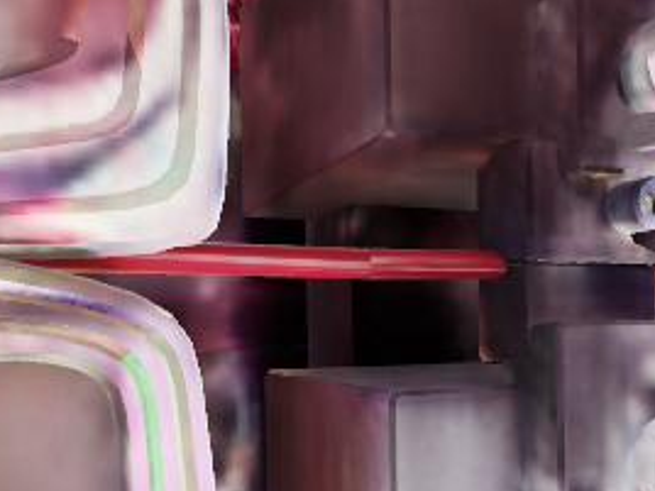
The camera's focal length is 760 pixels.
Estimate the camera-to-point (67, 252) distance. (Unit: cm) It's roughly 7.8 cm from the lens.
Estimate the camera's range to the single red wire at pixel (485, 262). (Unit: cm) That's 9.0 cm.
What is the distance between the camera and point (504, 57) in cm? Its depth is about 9.3 cm.
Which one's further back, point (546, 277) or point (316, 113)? point (316, 113)
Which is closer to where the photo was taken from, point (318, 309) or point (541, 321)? It's point (541, 321).
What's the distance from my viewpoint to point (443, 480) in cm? Roughly 8.2 cm.
